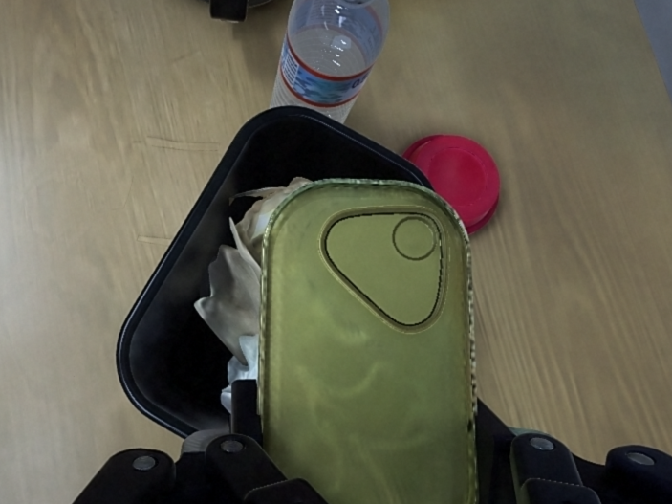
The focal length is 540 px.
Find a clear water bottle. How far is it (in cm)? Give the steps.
Pixel: (339, 59)
Edge pixels: (285, 34), (379, 54)
Size in the image = √((379 - 285)² + (54 - 34)²) = 96 px
Actual size ≈ 6.2 cm
Depth = focal length × actual size / size in the image = 540 × 6.2 / 96 = 34.9 cm
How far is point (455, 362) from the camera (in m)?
0.14
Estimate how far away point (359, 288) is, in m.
0.14
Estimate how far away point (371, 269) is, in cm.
14.5
